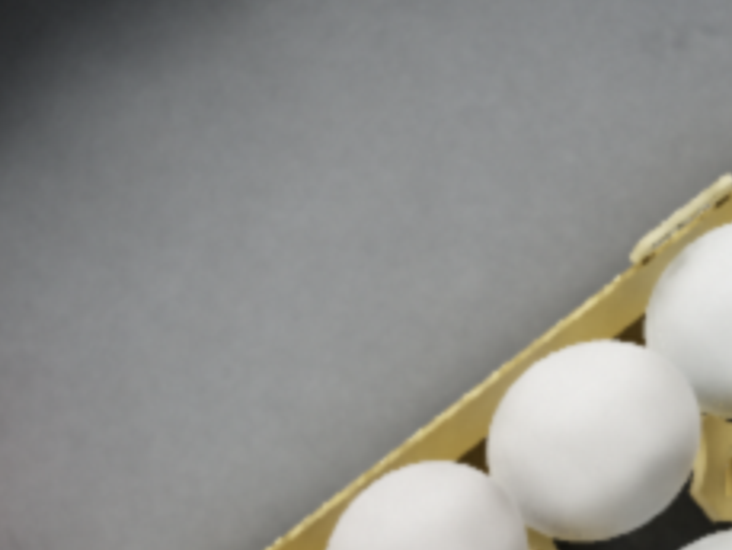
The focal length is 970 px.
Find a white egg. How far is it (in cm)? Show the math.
Location: (557, 426)
Endpoints: (540, 360), (652, 517)
Size in pixels = √((652 - 540)² + (517 - 360)²) = 193 px
True size ≈ 3.6 cm
Distance from the camera = focal length · true size / size in pixels = 970 · 3.6 / 193 = 18.1 cm
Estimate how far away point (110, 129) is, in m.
0.252
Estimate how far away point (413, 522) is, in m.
0.173
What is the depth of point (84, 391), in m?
0.238
